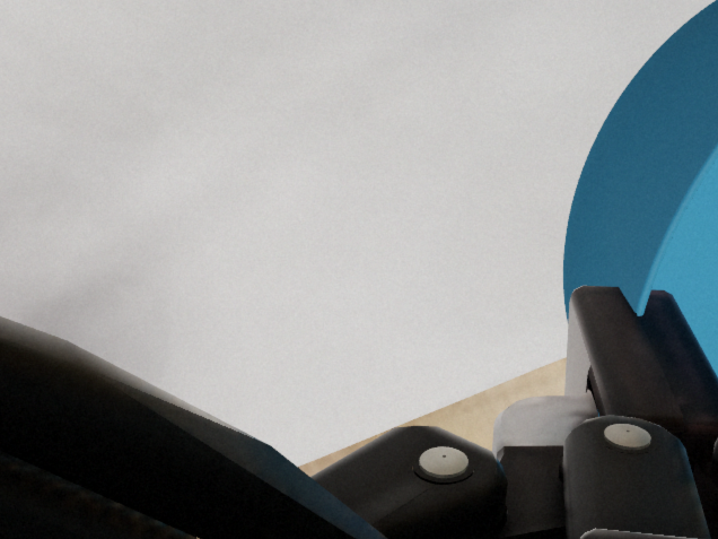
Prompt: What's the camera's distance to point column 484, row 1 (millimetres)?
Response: 257 mm

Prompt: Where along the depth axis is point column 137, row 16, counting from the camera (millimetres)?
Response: 241 mm

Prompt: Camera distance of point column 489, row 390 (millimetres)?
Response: 302 mm

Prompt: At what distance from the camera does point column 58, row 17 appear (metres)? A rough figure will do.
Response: 0.24 m

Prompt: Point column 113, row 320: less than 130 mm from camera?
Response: no

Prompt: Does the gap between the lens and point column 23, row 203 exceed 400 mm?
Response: no

